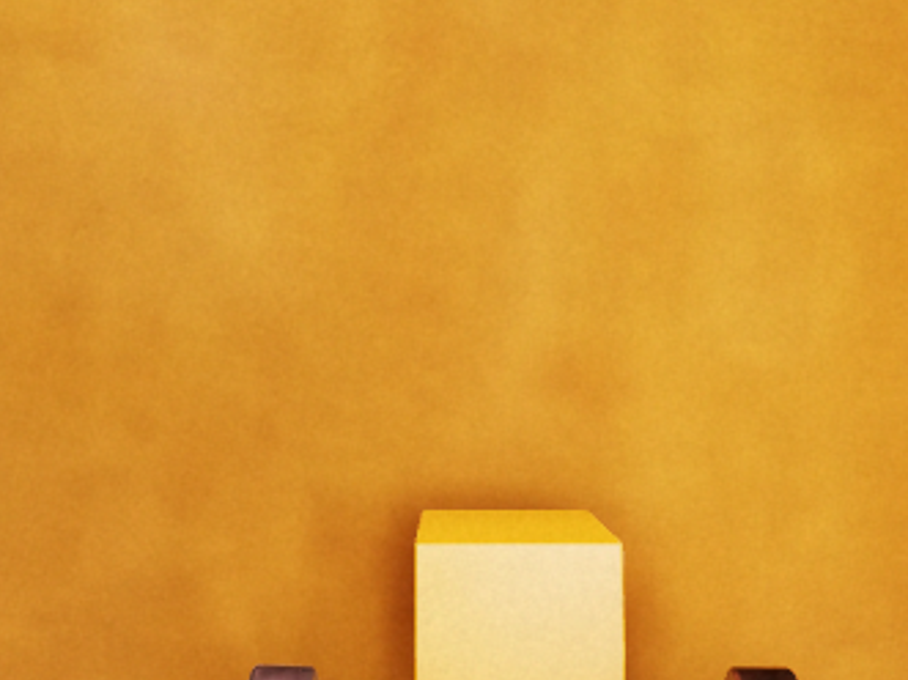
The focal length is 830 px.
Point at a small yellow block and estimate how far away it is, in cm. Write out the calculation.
Location: (486, 588)
Edge pixels: (414, 633), (624, 633)
Apparent size = 624 − 414 = 210 px
Physical size ≈ 2.5 cm
Distance from the camera = focal length × physical size / apparent size = 830 × 2.5 / 210 = 9.9 cm
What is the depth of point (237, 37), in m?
0.132
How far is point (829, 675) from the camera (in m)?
0.124
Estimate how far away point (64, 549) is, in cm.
12.6
